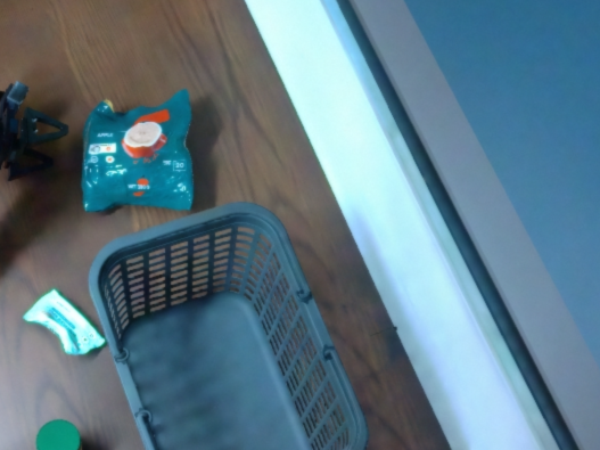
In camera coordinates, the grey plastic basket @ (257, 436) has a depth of 2.12 m.
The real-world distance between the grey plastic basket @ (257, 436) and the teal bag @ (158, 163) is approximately 0.48 m.
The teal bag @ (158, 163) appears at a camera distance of 2.25 m.
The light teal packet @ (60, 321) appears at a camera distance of 2.17 m.
